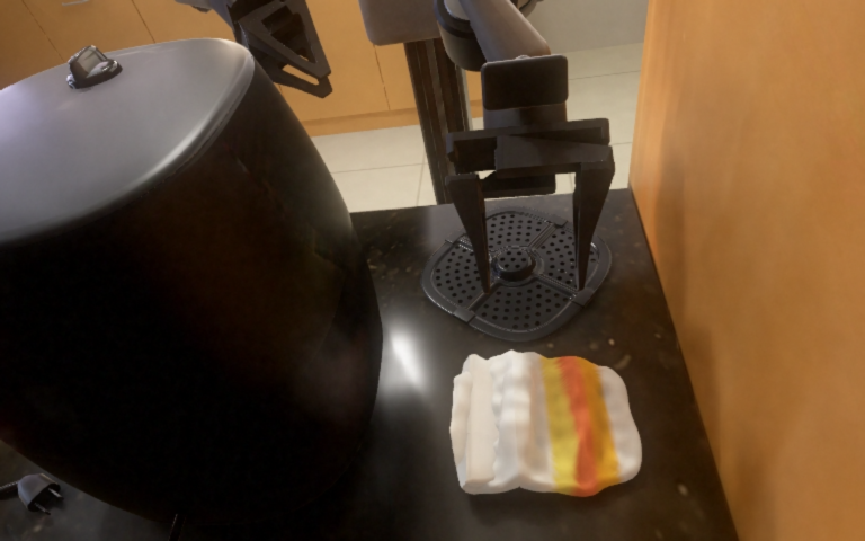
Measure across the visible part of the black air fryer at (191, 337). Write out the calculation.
Real span ≈ 29.1 cm
Edges: (191, 38), (191, 524)
Span in the image = 524 − 38 = 486 px
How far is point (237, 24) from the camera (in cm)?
50.5
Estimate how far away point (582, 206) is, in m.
0.320
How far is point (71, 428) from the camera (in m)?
0.253
